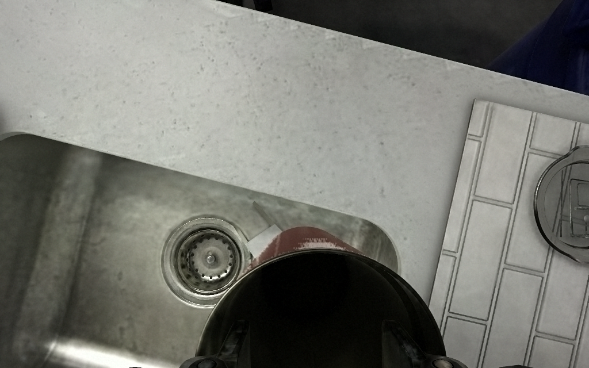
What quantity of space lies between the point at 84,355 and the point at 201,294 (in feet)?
0.528

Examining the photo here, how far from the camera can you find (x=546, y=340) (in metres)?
0.296

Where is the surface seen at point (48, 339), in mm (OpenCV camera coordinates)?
(-310, 196, 449)

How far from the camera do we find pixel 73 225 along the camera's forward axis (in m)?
0.450

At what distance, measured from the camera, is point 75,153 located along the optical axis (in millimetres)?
439

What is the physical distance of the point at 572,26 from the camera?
1.508 feet

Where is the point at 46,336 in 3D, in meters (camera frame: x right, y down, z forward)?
(-0.312, 0.191, 0.449)

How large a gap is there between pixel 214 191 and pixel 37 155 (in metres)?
0.195

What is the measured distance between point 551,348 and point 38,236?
1.768 ft

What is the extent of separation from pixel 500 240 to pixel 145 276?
39.9 cm

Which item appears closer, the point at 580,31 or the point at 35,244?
the point at 35,244

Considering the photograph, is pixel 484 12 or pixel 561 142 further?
pixel 484 12

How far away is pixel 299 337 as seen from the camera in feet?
0.749

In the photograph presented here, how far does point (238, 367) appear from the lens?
0.114m

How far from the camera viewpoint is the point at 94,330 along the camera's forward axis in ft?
1.482

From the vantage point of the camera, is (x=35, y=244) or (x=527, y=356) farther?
(x=35, y=244)

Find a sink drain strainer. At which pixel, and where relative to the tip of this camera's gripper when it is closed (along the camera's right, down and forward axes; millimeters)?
(201, 268), offset (-135, 48, 332)

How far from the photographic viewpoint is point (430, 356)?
118mm
